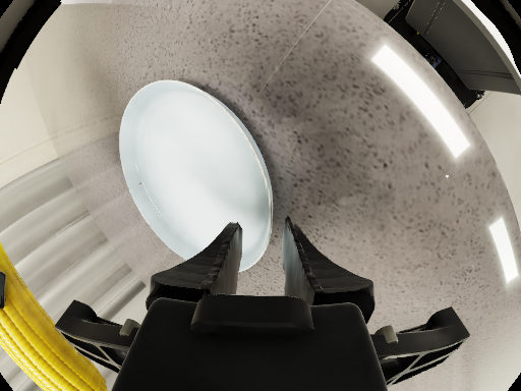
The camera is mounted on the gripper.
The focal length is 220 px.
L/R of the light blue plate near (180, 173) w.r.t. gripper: Left
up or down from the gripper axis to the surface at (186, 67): Up
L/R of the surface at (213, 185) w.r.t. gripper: Left
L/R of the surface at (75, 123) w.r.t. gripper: Left
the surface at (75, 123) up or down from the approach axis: Up
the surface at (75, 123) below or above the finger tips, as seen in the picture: Above
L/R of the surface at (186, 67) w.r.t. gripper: Left
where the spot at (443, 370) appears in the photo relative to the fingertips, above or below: Below
